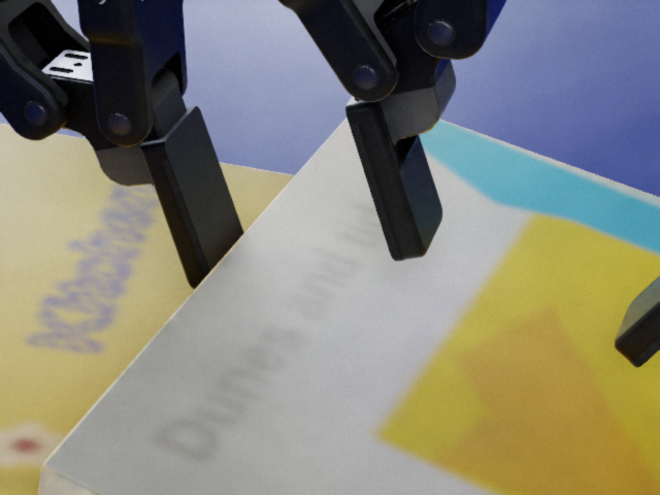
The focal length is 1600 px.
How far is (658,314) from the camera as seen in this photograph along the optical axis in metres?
0.323

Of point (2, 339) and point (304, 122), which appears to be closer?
point (2, 339)

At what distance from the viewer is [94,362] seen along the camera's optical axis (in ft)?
1.201

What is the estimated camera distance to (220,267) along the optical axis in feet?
1.178

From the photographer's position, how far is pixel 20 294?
38.5 cm

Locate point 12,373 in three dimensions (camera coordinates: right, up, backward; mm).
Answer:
(-71, -28, -358)

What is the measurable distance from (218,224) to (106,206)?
66 mm

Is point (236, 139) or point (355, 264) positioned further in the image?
point (236, 139)

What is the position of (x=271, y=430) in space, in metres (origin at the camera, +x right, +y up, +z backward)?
(-0.011, -0.035, -0.311)

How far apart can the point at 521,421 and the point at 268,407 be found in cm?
5.3

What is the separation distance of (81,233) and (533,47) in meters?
0.253

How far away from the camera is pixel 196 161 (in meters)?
0.361

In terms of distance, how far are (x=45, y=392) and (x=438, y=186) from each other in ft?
0.388

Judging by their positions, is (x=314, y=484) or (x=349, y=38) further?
(x=349, y=38)

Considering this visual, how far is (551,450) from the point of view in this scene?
323 millimetres

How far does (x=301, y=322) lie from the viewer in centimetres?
34.6

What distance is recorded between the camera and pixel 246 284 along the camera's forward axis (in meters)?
0.355

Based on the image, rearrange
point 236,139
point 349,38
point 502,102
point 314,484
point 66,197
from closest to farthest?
1. point 314,484
2. point 349,38
3. point 66,197
4. point 236,139
5. point 502,102

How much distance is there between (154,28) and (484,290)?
97mm

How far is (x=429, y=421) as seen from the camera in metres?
0.323

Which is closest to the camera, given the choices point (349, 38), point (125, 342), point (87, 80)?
point (349, 38)

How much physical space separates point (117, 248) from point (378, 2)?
113mm

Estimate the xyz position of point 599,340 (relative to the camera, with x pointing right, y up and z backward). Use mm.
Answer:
(61, -21, -363)
